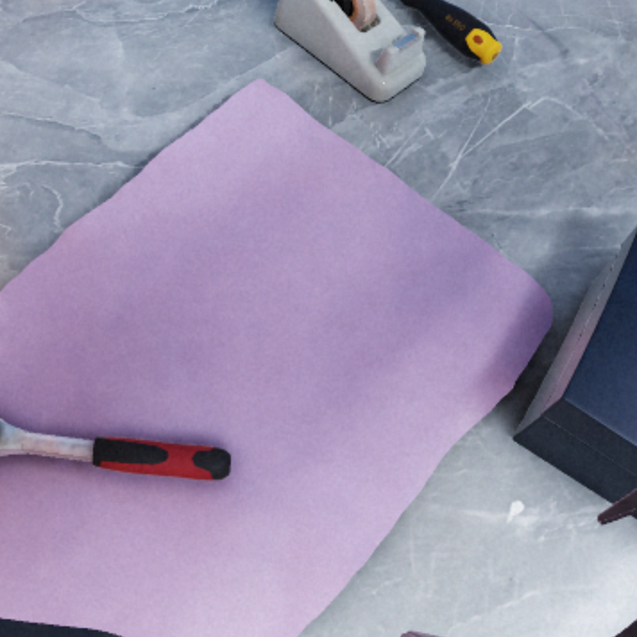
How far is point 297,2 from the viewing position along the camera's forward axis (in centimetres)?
48.2

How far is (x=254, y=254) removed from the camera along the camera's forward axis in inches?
16.79

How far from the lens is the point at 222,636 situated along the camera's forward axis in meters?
0.337

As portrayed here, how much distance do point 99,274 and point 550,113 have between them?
34.9 cm

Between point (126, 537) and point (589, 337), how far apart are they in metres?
0.258

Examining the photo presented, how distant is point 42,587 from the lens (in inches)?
13.15

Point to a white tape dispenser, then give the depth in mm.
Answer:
[383,68], 472 mm

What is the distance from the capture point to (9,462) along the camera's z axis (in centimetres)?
35.8

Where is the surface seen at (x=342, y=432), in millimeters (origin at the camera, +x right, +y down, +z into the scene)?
(14, 62, 390)

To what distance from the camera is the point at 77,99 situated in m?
0.469

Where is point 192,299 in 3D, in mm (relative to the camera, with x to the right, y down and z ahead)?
(-73, -11, 410)

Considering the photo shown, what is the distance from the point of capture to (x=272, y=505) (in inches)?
14.51

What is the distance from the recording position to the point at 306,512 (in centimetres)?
36.8
